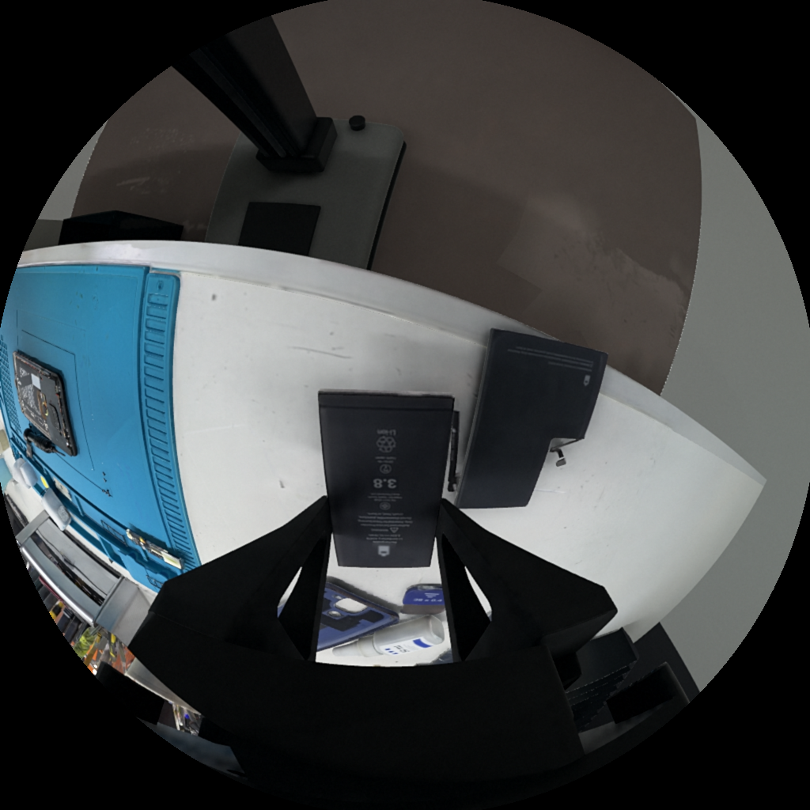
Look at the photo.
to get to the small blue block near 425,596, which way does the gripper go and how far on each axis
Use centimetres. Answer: Right: 2.4 cm; down: 10.9 cm; forward: 2.3 cm.
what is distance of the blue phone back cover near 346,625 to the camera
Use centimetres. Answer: 18.8 cm.
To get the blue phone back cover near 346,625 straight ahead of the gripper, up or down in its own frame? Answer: Down.
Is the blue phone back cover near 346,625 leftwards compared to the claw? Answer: Yes.
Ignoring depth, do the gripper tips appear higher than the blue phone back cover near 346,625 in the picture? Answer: Yes.
